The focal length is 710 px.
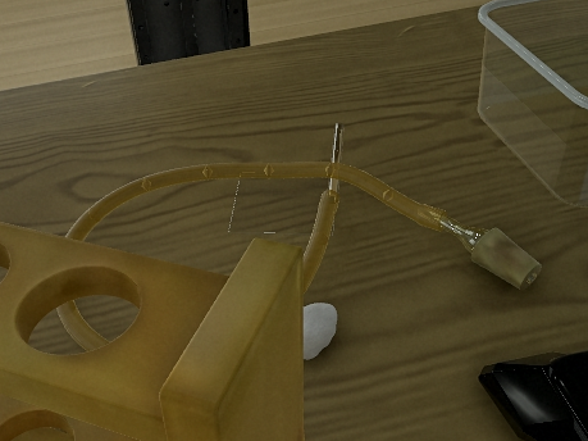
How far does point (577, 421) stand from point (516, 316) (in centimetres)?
7.2

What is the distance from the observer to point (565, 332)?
31.9cm

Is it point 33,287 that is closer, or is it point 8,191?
point 33,287

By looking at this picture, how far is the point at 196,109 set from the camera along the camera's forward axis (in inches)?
18.57

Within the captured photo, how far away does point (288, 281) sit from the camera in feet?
0.48

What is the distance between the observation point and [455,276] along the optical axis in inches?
13.66

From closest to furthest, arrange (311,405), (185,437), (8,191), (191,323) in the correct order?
1. (185,437)
2. (191,323)
3. (311,405)
4. (8,191)

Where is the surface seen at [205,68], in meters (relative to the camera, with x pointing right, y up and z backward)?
(-0.064, 0.111, -0.515)

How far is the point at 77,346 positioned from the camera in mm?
318

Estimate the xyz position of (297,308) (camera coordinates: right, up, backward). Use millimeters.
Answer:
(1, -20, -160)

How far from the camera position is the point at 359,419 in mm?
286

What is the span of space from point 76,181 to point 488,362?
0.25m

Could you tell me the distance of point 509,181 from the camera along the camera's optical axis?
1.322 feet

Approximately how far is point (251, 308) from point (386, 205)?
0.26 metres

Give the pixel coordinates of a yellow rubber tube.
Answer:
(349, 174)

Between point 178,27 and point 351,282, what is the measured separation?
0.66m

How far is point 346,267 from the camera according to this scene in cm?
35.4

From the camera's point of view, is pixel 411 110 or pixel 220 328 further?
pixel 411 110
